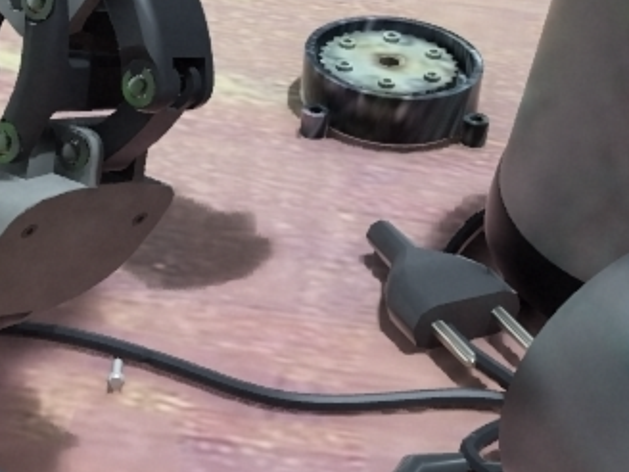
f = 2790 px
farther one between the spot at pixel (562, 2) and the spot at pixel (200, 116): spot at pixel (200, 116)
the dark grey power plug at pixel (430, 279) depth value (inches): 30
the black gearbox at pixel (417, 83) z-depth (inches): 33
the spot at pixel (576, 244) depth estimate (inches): 29
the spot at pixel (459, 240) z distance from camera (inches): 31
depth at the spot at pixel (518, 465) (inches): 25
